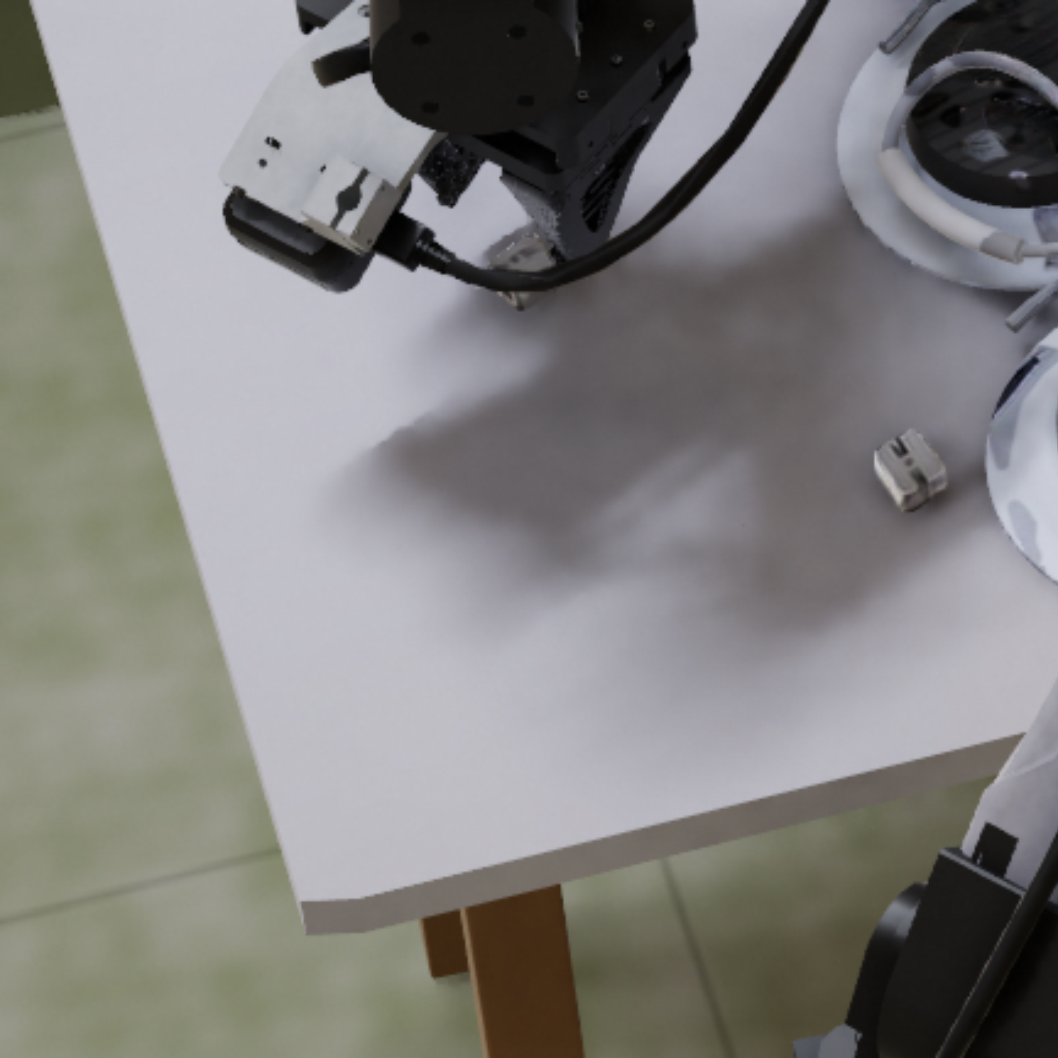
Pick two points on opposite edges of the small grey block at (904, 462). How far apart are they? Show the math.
True span: about 2.1 cm
Opposite edges: (889, 441), (931, 499)
Span in pixels = sqrt((931 - 889)^2 + (499 - 441)^2) = 72 px
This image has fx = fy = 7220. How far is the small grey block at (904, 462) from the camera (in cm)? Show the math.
Depth = focal length * true span / span in pixels = 7220 * 2.1 / 72 = 210.6 cm
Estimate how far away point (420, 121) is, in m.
1.971
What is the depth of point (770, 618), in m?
2.086
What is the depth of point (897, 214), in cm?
217.9
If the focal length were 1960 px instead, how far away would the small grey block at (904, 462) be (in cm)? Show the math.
Depth = focal length * true span / span in pixels = 1960 * 2.1 / 72 = 57.2 cm
